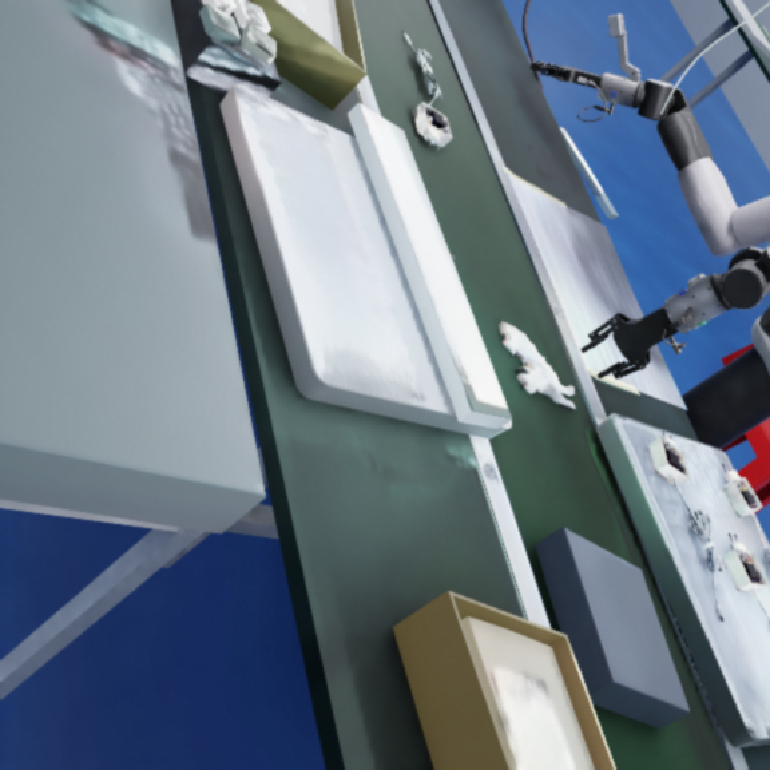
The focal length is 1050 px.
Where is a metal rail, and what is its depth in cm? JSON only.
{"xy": [587, 396], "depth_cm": 167.9}
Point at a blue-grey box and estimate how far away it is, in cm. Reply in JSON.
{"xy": [620, 662], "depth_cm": 123.4}
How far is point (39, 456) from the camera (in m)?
0.848
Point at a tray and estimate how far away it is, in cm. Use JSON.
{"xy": [349, 253], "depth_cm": 132.1}
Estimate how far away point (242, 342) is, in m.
1.161
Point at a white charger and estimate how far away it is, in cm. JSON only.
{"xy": [743, 566], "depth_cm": 160.8}
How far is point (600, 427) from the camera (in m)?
1.626
